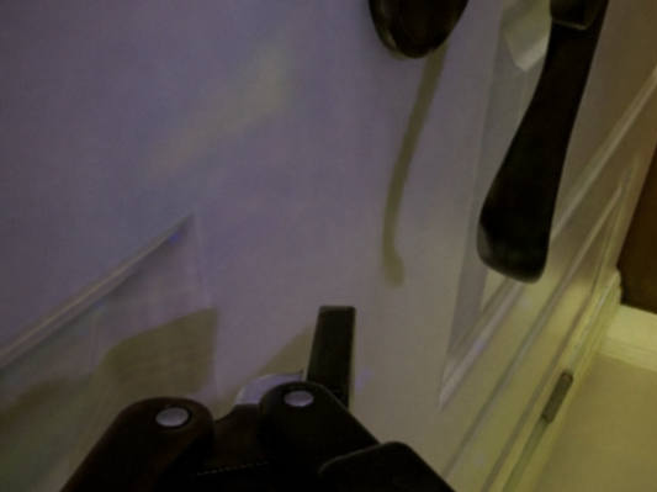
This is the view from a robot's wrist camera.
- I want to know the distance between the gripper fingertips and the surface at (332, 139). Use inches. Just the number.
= 2.9
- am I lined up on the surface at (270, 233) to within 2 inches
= no
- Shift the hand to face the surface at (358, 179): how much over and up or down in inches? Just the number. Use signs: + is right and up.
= -1.5, 0.9
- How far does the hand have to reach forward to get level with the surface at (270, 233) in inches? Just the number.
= 1.1
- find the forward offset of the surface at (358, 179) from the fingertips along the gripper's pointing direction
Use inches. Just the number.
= 2.6
